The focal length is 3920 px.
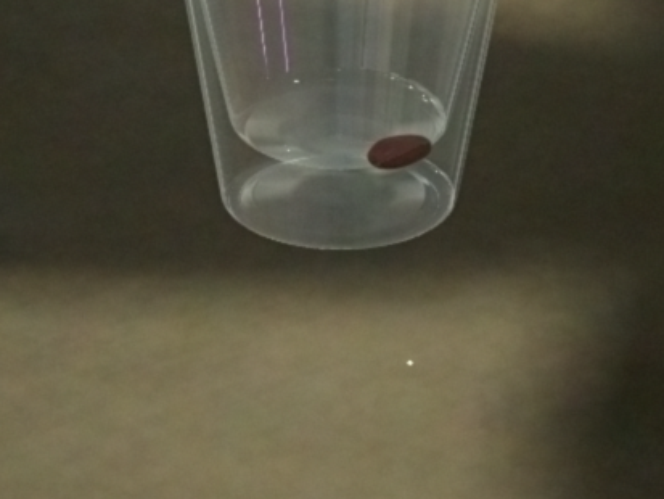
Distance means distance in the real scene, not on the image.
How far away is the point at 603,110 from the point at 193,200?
10.1 centimetres

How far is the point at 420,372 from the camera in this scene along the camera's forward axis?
76.5cm

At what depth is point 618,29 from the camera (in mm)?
910

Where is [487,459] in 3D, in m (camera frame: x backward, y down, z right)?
(-0.736, 0.039, 0.029)

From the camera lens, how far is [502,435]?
744 mm

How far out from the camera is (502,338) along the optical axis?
777 millimetres

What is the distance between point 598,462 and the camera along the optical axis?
735 mm

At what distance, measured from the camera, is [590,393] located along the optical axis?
0.76 metres

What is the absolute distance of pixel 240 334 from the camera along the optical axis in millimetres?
778

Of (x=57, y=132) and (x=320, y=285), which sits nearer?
(x=320, y=285)

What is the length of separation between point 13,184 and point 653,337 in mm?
148

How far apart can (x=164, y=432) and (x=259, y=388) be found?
2.5cm

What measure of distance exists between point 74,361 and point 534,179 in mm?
124

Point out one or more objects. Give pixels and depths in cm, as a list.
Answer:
- clear cup (344, 152): 79.3 cm

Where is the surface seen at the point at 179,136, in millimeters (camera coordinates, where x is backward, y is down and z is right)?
(-858, -25, -33)

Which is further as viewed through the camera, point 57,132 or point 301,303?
point 57,132

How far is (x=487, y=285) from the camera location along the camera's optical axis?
79.7 cm

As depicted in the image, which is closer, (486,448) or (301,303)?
(486,448)
